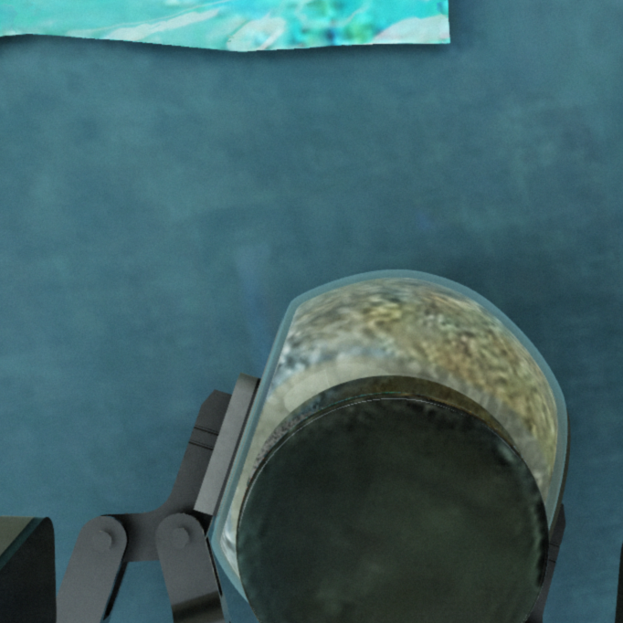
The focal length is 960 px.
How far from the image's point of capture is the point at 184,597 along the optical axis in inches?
9.39

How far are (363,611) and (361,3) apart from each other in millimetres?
174

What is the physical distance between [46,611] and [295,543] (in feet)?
0.212

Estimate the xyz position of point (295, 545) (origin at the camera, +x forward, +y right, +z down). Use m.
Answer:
(0.197, -0.003, 0.048)

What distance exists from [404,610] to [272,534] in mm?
32

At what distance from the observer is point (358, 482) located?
19.5 cm

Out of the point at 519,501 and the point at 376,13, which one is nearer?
the point at 519,501

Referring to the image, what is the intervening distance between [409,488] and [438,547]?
14 millimetres

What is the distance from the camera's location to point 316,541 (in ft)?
0.646

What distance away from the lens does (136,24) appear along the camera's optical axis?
290 mm

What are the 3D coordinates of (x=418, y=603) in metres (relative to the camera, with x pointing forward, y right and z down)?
(0.198, 0.022, 0.061)

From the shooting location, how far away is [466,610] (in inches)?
7.78

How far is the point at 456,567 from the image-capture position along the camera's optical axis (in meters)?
0.197

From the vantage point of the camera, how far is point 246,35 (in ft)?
0.943

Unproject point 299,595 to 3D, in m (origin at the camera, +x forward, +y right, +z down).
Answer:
(0.199, -0.002, 0.059)

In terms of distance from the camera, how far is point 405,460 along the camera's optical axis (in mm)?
194

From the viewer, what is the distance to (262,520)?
196mm

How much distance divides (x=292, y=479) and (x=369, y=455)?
16 millimetres
